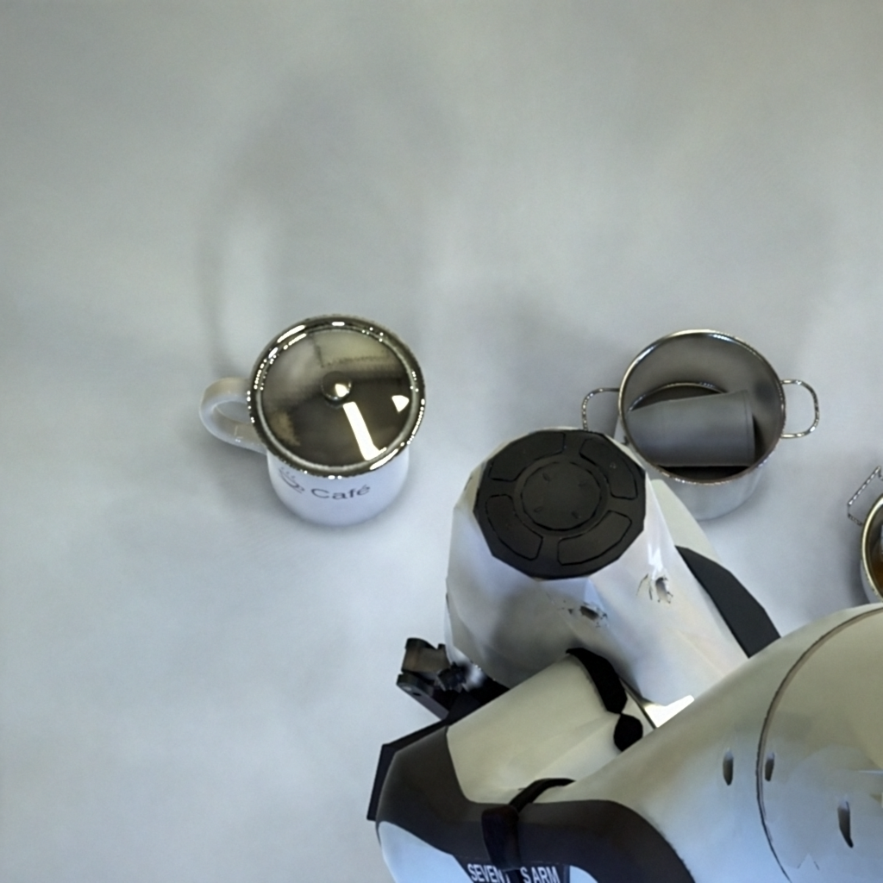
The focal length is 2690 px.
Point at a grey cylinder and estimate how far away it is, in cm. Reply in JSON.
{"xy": [672, 426], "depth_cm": 153.1}
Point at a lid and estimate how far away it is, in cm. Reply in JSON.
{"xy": [302, 385], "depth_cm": 146.6}
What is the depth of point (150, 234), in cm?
161.5
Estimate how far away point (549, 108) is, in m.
1.65
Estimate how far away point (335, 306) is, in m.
1.60
